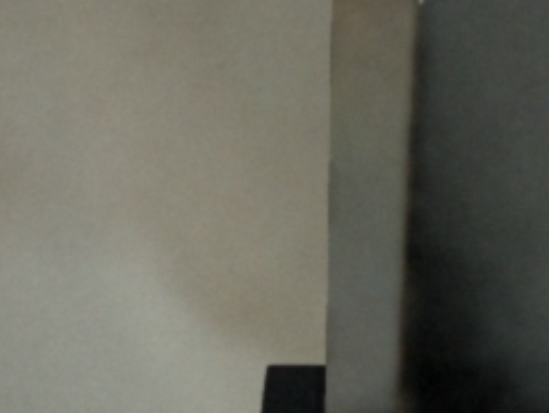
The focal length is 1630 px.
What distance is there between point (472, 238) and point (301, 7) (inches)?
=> 6 in
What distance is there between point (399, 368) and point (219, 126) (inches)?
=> 7 in
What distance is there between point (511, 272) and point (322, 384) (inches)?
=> 2 in
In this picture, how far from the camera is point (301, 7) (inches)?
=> 10 in
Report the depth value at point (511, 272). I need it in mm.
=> 136 mm
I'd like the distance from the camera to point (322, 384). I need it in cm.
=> 18 cm
